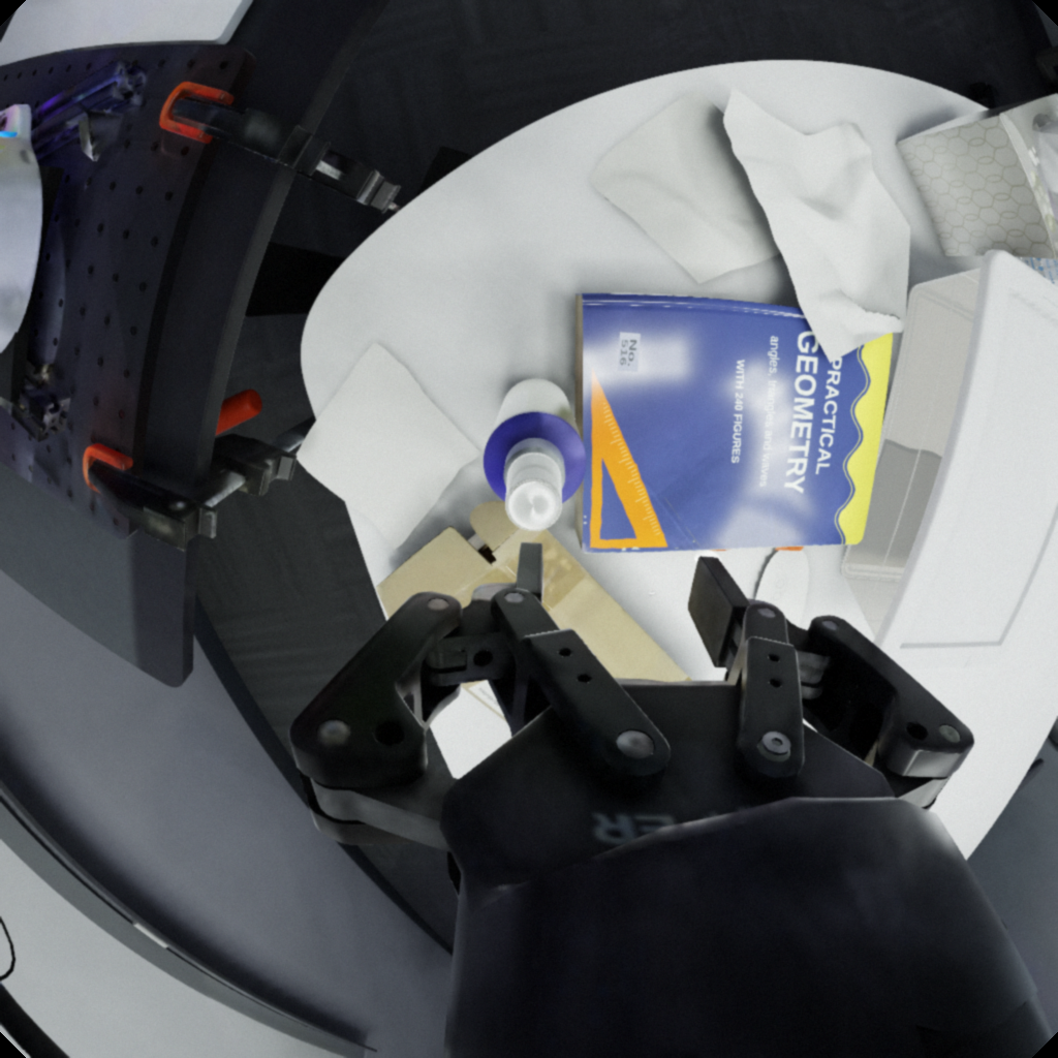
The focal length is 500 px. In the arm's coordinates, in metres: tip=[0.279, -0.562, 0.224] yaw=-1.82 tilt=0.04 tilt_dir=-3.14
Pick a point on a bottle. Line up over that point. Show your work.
Bottle: pixel (546, 408)
Where the gripper would land: (574, 428)
Gap right in the image ≈ -0.027 m
Gap up in the image ≈ 0.037 m
Image right, in the arm's axes = (cos(yaw), sin(yaw)) = (cos(-1.82), sin(-1.82)) = (-0.247, -0.969)
Image up, in the arm's axes = (-sin(yaw), cos(yaw)) = (0.969, -0.247)
Move = gap right × image right + gap up × image up = -0.027 × (-0.247, -0.969) + 0.037 × (0.969, -0.247) = (0.043, 0.017) m
Target = tip + move = (0.279, -0.562) + (0.043, 0.017) = (0.322, -0.545) m
Distance to move = √(0.043² + 0.017²) = 0.046 m
Lined up before the move (within 0.02 m)? 0.046 ≥ 0.02, so no
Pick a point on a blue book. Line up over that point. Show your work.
Blue book: pixel (721, 437)
Where the gripper would land: (574, 428)
Gap right in the image ≈ 0.099 m
Gap up in the image ≈ 0.015 m
Image right, in the arm's axes = (cos(yaw), sin(yaw)) = (cos(-1.82), sin(-1.82)) = (-0.247, -0.969)
Image up, in the arm's axes = (-sin(yaw), cos(yaw)) = (0.969, -0.247)
Move = gap right × image right + gap up × image up = 0.099 × (-0.247, -0.969) + 0.015 × (0.969, -0.247) = (-0.010, -0.100) m
Target = tip + move = (0.279, -0.562) + (-0.010, -0.100) = (0.269, -0.662) m
Distance to move = √((-0.010)² + (-0.100)²) = 0.100 m
Lined up before the move (within 0.02 m)? 0.100 ≥ 0.02, so no
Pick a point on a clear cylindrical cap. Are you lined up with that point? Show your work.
Clear cylindrical cap: pixel (527, 506)
Where the gripper would land: (574, 428)
Gap right in the image ≈ -0.033 m
Gap up in the image ≈ 0.010 m (measured parallel to the ground, though from here the point appears below the landing spot)
Image right, in the arm's axes = (cos(yaw), sin(yaw)) = (cos(-1.82), sin(-1.82)) = (-0.247, -0.969)
Image up, in the arm's axes = (-sin(yaw), cos(yaw)) = (0.969, -0.247)
Move = gap right × image right + gap up × image up = -0.033 × (-0.247, -0.969) + 0.010 × (0.969, -0.247) = (0.018, 0.030) m
Target = tip + move = (0.279, -0.562) + (0.018, 0.030) = (0.297, -0.532) m
Distance to move = √(0.018² + 0.030²) = 0.035 m
Lined up (within 0.02 m)? 0.035 ≥ 0.02, so no
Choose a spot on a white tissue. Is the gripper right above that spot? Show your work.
White tissue: pixel (373, 470)
Where the gripper would land: (574, 428)
Gap right in the image ≈ -0.156 m
Gap up in the image ≈ -0.044 m
Image right, in the arm's axes = (cos(yaw), sin(yaw)) = (cos(-1.82), sin(-1.82)) = (-0.247, -0.969)
Image up, in the arm's axes = (-sin(yaw), cos(yaw)) = (0.969, -0.247)
Move = gap right × image right + gap up × image up = -0.156 × (-0.247, -0.969) + (-0.044) × (0.969, -0.247) = (-0.004, 0.162) m
Target = tip + move = (0.279, -0.562) + (-0.004, 0.162) = (0.275, -0.400) m
Distance to move = √((-0.004)² + 0.162²) = 0.162 m
Lined up (within 0.02 m)? 0.162 ≥ 0.02, so no
